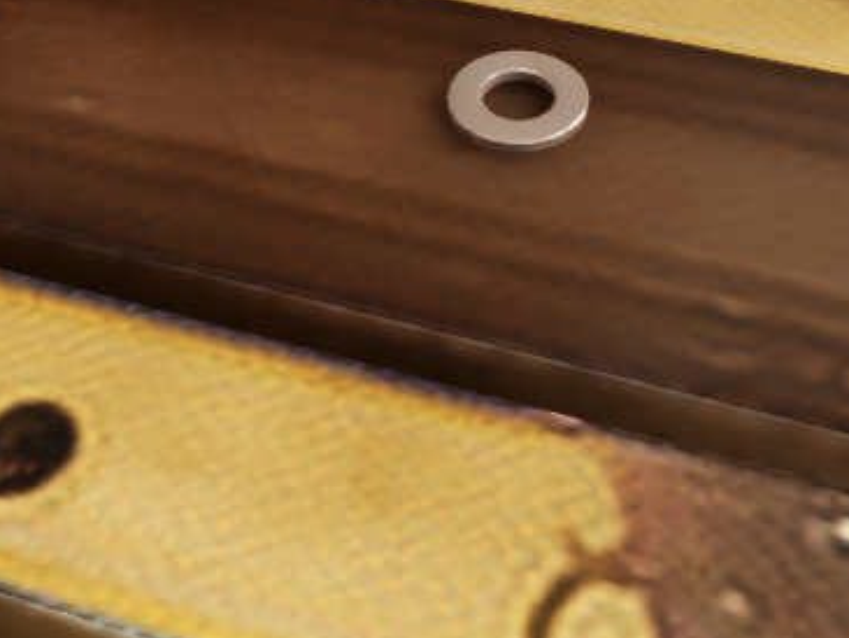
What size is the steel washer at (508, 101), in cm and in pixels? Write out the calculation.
True size ~ 2.3 cm
Endpoints: (447, 101), (587, 101)
Size in the image = 587 - 447 = 140 px
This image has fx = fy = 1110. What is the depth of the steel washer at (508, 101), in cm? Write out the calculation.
Distance = focal length * true size / size in the image = 1110 * 2.3 / 140 = 18.2 cm
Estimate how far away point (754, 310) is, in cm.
15.5
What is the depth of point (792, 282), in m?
0.16
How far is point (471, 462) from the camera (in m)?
0.14
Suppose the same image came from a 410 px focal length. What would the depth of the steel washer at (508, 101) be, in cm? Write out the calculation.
Distance = focal length * true size / size in the image = 410 * 2.3 / 140 = 6.7 cm
